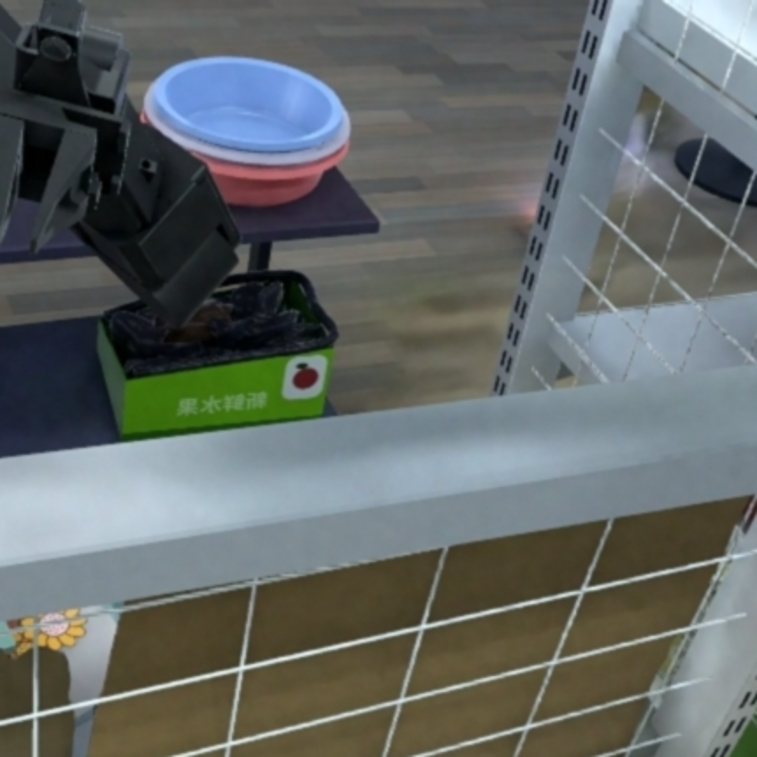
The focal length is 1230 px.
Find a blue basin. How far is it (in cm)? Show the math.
Position in the image: (197, 93)
Endpoints: (153, 91), (343, 118)
Span in the image = √((343 - 153)² + (118 - 91)²) = 192 px
True span ≈ 34.4 cm
Distance from the camera = focal length · true span / span in the image = 1230 · 34.4 / 192 = 220.4 cm
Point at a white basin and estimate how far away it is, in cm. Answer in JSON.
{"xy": [157, 118], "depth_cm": 214.4}
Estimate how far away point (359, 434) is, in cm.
60.8
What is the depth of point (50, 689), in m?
0.66
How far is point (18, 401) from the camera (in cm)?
242.7
